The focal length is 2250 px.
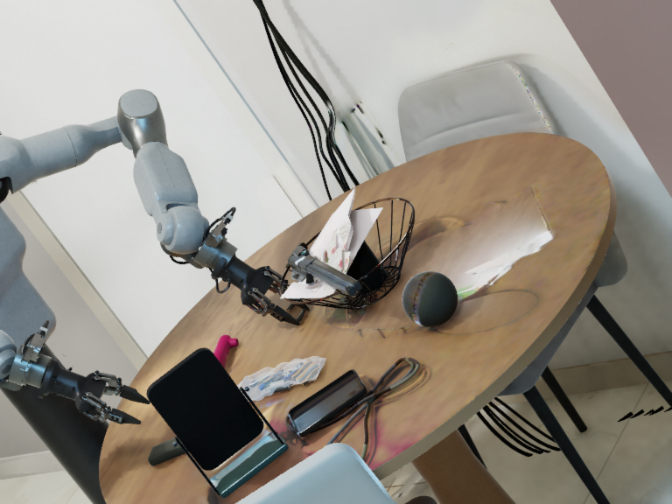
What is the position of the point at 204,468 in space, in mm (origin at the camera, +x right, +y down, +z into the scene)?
(-238, 391, 4058)

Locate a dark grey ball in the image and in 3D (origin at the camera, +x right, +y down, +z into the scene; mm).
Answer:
(427, 309), at (164, 103, 4034)

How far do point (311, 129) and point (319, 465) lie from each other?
139.7 cm

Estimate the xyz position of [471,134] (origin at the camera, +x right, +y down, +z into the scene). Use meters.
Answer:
(0.285, -0.249, 4.743)

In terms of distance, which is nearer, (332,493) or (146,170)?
(332,493)

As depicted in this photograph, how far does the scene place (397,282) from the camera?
4.324 m

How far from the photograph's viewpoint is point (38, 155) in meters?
4.566

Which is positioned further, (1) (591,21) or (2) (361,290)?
(2) (361,290)

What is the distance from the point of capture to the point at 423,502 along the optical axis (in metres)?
4.280

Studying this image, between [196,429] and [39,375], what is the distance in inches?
15.02

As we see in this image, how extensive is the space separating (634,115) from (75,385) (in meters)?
1.164

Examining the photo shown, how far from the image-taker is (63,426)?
455.6cm

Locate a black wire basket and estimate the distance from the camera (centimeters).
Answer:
(406, 248), 426.4 centimeters

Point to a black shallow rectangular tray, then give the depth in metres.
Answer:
(327, 398), 4.083 metres

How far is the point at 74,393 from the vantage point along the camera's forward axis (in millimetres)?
4213

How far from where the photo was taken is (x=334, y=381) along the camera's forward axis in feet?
13.457

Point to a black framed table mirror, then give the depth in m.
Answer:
[222, 411], 4.008 m

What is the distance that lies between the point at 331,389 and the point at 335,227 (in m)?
0.366

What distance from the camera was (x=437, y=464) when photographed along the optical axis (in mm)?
4400

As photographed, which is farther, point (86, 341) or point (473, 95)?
point (86, 341)

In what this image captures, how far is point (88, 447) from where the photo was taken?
15.041 feet
